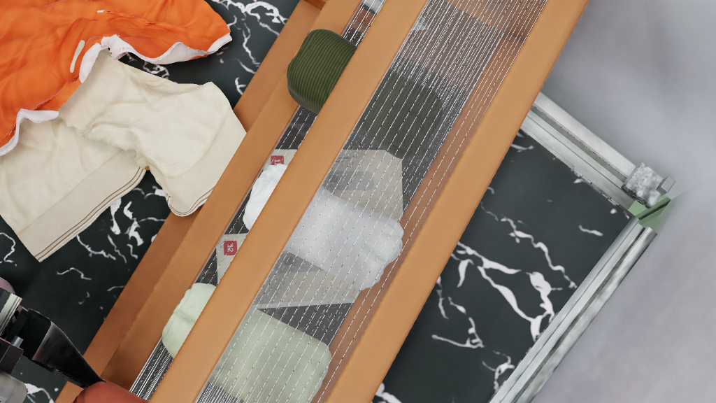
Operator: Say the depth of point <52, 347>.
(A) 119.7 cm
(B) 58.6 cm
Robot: (B)
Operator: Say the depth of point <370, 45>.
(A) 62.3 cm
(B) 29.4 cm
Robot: (A)
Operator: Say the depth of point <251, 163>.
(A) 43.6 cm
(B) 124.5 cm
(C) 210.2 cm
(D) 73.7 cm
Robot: (D)
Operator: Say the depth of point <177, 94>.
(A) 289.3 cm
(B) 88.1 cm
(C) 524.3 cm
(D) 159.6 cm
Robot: (B)
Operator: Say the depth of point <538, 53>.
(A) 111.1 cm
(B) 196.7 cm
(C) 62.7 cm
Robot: (C)
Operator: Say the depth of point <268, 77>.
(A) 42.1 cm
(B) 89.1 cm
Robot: (B)
